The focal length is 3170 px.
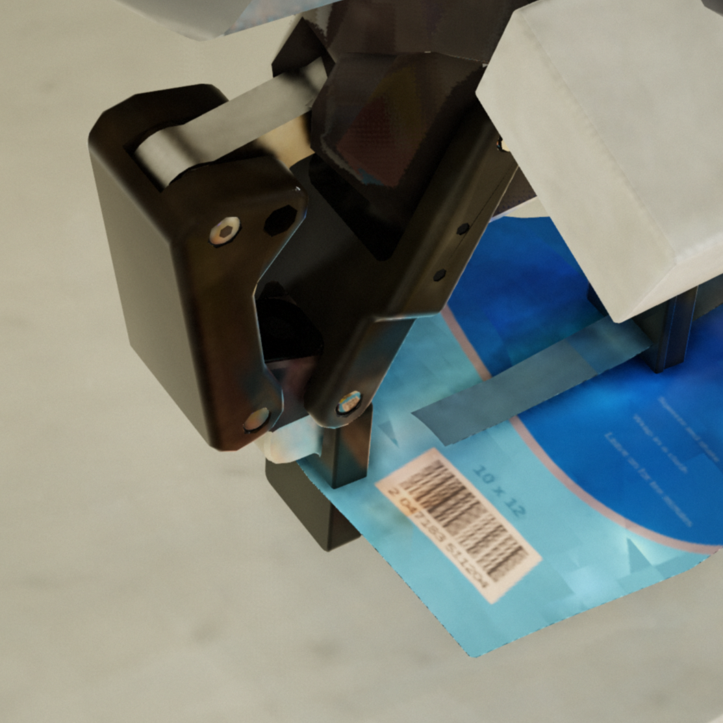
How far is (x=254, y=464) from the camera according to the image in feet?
2.123

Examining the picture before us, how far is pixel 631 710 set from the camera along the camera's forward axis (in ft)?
1.948

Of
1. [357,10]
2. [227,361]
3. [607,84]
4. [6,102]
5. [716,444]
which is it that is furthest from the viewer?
[6,102]

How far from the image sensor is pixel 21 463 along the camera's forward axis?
64.9cm

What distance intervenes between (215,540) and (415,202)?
0.154 m

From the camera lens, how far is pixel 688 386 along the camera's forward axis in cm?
57.2

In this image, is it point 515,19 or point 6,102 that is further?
point 6,102

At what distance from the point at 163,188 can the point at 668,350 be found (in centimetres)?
13.5

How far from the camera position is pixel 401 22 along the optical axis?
454 mm

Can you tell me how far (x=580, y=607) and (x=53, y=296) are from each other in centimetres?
19.6

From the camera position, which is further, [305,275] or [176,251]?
[305,275]

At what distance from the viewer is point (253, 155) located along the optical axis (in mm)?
473

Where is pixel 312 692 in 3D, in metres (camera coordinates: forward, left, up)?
(0.599, 0.009, -0.063)

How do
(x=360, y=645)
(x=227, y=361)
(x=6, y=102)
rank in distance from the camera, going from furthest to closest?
(x=6, y=102)
(x=360, y=645)
(x=227, y=361)

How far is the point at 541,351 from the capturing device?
56.4cm

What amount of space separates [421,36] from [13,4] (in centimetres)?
33.5

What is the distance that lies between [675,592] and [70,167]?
18.9cm

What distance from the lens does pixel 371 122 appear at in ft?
1.553

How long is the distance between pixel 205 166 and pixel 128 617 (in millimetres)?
170

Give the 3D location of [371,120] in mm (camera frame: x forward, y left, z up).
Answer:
(473, -2, 36)

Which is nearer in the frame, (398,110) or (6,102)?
(398,110)

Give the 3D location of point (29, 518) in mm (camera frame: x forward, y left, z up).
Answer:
(637, 67, -31)

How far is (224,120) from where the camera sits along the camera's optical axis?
0.474 meters
